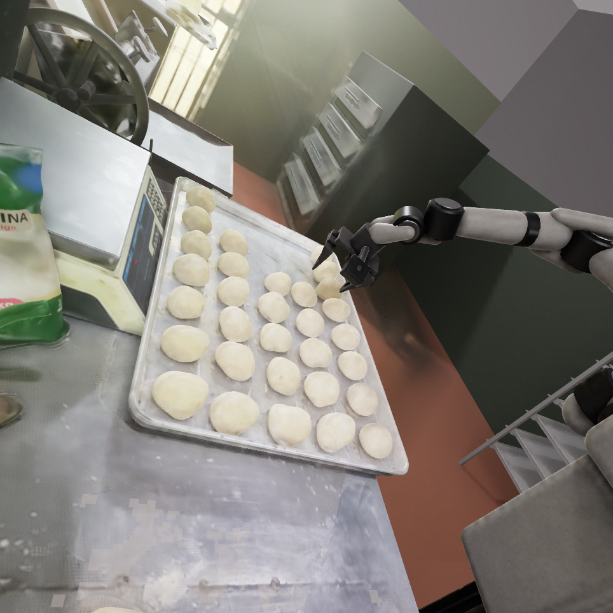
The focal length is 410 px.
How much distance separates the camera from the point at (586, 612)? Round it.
54 cm.
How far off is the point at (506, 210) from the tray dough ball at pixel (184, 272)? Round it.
58 cm.
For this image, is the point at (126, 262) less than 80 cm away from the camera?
Yes.
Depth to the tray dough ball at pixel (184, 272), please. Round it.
72 cm.
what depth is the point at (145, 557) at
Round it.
42 cm.
